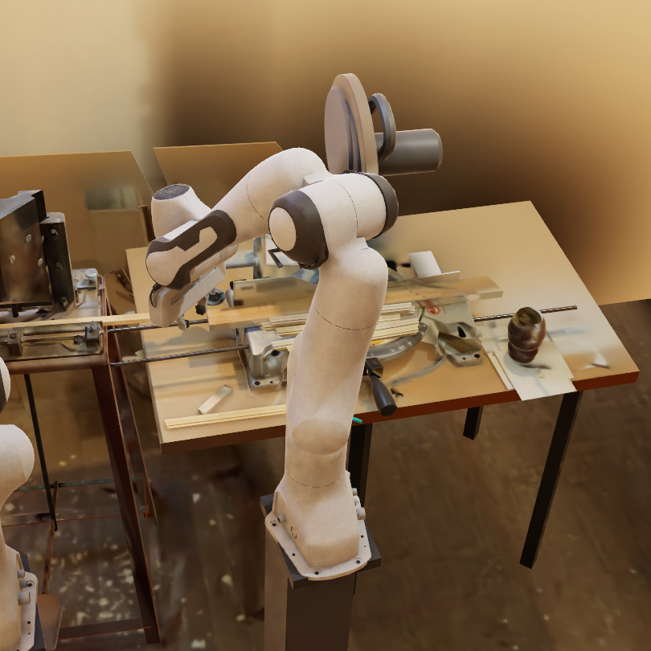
Of the spot at 315,322 and the dark brown rounded vessel near 522,349, the camera is farther from the dark brown rounded vessel near 522,349.
Of the spot at 315,513 and the spot at 261,362, the camera is farther from the spot at 261,362.
Of the spot at 51,552 and the spot at 149,259, the camera is farther from the spot at 51,552.
The 3D distance between the dark brown rounded vessel near 522,349 and the spot at 289,285 comes to 0.52 meters.
